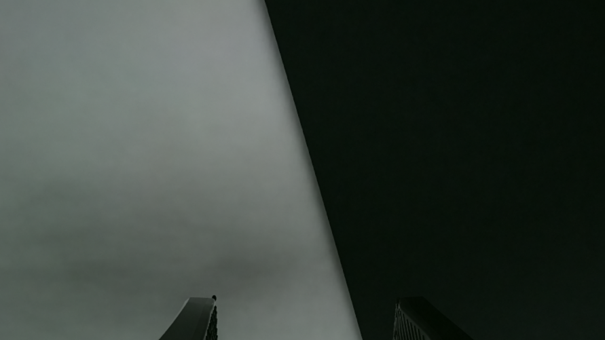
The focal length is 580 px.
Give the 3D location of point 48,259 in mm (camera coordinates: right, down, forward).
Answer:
(-65, 23, 146)

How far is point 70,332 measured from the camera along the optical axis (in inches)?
6.54

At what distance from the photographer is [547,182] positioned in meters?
0.158

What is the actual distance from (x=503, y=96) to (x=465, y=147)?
0.050 feet

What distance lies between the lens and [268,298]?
173 millimetres

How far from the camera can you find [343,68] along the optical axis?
0.122m

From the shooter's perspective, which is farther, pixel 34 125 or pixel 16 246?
pixel 16 246

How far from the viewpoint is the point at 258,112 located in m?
0.129

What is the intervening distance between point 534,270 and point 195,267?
0.105m

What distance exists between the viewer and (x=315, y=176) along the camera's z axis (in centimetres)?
14.5

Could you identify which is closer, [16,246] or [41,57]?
[41,57]

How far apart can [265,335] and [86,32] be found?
0.375 ft

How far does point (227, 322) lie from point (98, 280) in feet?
0.142

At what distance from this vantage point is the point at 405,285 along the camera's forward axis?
0.579 ft

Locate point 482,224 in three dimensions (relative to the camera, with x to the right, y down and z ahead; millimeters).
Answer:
(50, 15, 165)

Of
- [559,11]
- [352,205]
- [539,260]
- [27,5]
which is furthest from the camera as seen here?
[539,260]

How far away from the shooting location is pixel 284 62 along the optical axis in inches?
4.66

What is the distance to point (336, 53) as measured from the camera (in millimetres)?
119

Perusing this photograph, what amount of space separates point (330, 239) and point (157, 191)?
51mm

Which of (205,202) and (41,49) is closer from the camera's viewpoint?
(41,49)

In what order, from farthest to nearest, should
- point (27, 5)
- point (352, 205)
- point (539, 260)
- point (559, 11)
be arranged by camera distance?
point (539, 260) > point (352, 205) > point (559, 11) > point (27, 5)

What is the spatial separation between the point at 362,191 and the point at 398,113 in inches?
0.94

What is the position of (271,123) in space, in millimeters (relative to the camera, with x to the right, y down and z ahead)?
(-7, -10, 132)
